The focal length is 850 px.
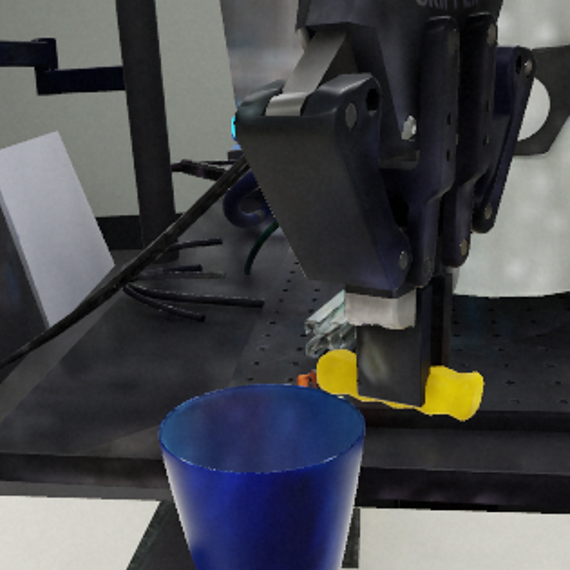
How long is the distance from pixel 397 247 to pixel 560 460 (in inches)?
10.58

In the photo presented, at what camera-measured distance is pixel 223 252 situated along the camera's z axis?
0.87m

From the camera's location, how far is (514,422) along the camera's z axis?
0.48 m

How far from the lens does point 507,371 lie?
20.66 inches

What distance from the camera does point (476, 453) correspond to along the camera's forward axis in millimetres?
455

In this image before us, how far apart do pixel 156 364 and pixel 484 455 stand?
0.24 meters

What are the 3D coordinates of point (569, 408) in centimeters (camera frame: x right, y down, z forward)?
(15.2, 6.8, 47.5)

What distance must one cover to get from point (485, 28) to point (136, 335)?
45.3cm

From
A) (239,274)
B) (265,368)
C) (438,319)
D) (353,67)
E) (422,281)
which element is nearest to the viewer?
(353,67)

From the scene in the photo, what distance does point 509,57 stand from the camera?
272 mm

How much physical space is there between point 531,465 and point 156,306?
0.34 metres

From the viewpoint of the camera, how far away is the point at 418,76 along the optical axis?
22.6 cm

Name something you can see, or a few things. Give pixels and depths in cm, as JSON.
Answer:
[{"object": "blue cup", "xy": [256, 525], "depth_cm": 29.1}]

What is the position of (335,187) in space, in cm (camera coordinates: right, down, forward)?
(1.1, -2.2, 20.1)

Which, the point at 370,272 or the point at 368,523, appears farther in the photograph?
the point at 368,523

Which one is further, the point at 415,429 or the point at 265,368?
the point at 265,368

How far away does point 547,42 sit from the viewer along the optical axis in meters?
0.51

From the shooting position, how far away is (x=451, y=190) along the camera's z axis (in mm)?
252
